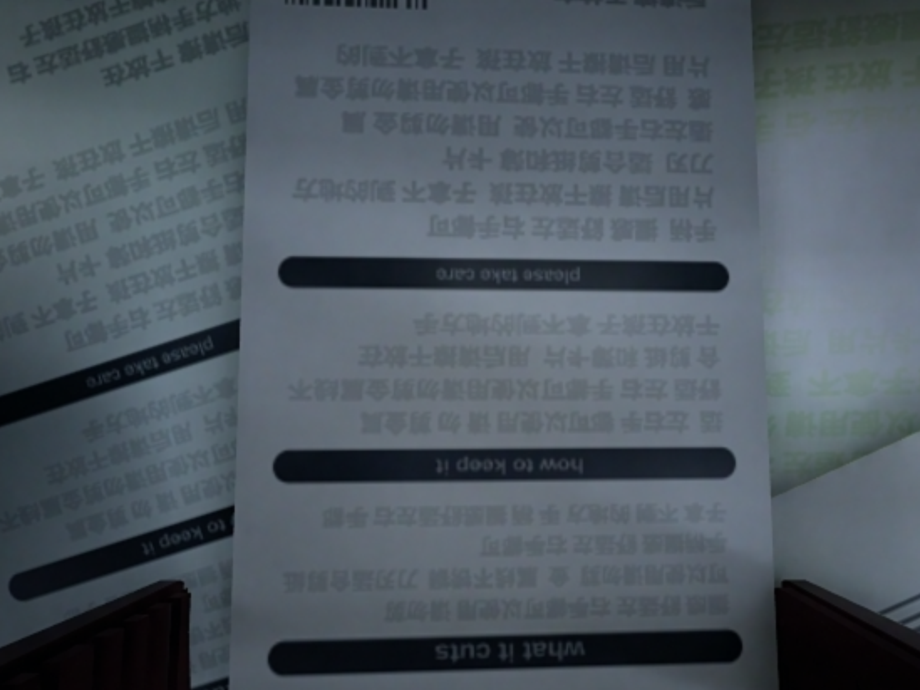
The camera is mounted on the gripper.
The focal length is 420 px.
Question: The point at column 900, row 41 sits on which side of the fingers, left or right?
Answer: Right.

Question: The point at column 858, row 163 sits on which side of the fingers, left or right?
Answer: Right.

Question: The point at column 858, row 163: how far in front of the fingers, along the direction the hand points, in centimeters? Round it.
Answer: Approximately 1 centimeter.

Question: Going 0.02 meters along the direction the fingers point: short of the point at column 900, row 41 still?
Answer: No.

